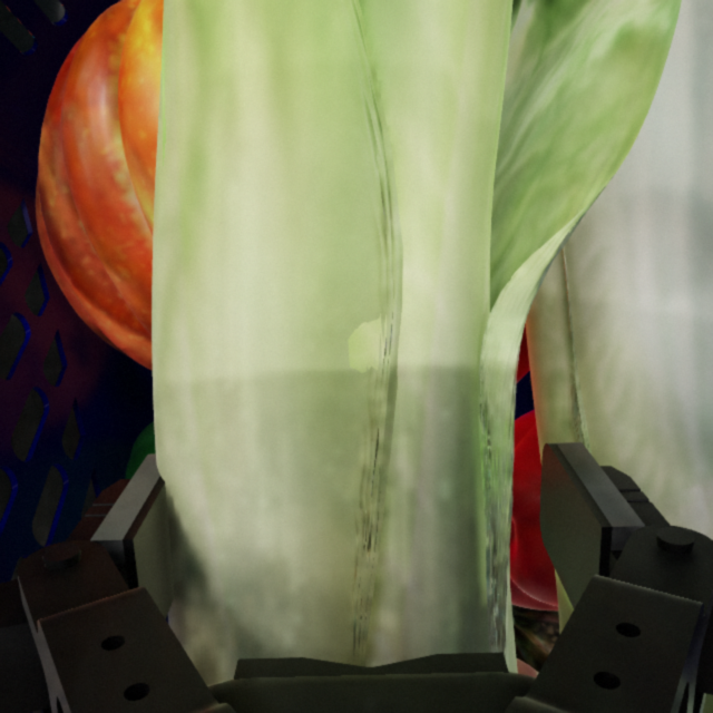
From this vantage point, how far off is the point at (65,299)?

30.1 centimeters.

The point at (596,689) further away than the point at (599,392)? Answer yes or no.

No.

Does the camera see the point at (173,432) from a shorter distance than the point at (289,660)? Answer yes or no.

No.

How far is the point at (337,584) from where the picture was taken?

11.0 centimeters.

